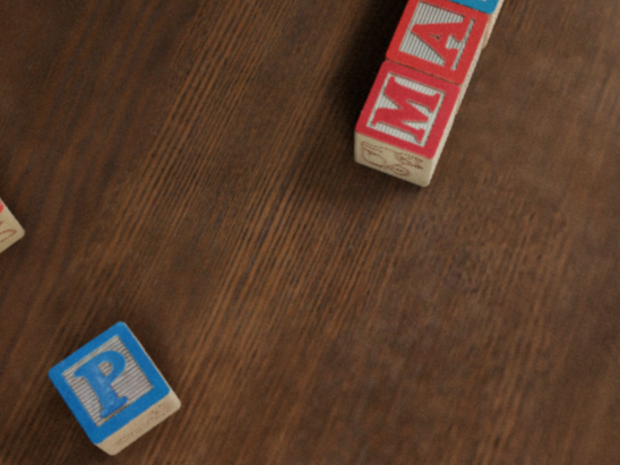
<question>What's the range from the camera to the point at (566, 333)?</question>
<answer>That's 0.430 metres.</answer>
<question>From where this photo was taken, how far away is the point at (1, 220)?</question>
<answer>Maybe 0.421 metres.</answer>
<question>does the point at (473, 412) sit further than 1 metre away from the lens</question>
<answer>Nope.</answer>
